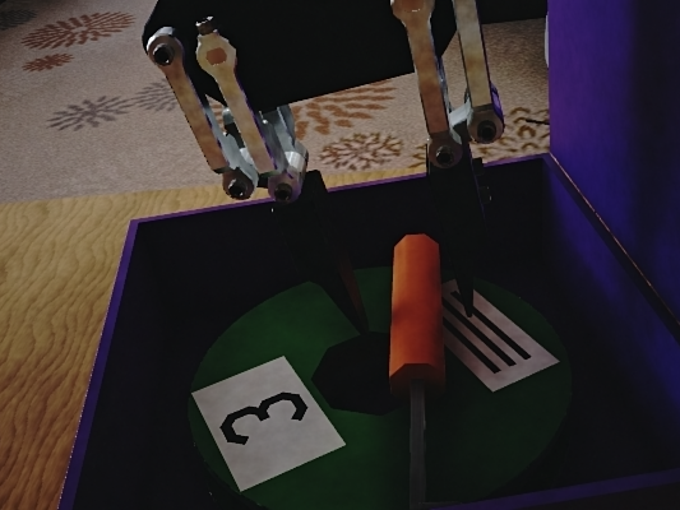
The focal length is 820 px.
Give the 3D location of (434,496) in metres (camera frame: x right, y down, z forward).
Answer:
(0.026, 0.066, 0.224)

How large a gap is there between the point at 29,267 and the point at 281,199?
0.754ft

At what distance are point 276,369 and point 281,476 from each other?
49 millimetres

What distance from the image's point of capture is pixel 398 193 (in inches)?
13.03

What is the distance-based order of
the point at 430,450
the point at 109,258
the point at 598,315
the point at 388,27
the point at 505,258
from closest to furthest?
the point at 388,27 → the point at 430,450 → the point at 598,315 → the point at 505,258 → the point at 109,258

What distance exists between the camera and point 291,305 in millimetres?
310

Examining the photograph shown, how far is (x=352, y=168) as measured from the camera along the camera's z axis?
198.4 centimetres

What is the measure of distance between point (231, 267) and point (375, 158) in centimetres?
169.6

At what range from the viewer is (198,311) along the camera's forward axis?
35.2 cm

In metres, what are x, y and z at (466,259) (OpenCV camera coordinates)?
(0.039, 0.001, 0.251)

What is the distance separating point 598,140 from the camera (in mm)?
272

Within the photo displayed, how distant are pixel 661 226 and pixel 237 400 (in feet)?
0.464

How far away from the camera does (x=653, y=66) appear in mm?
219

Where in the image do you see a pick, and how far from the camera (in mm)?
[412,306], 271 mm

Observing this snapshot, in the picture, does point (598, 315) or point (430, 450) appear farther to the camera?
point (598, 315)

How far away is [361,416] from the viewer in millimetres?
254

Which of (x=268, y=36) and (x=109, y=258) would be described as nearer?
(x=268, y=36)

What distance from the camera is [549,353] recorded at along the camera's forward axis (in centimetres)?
26.8
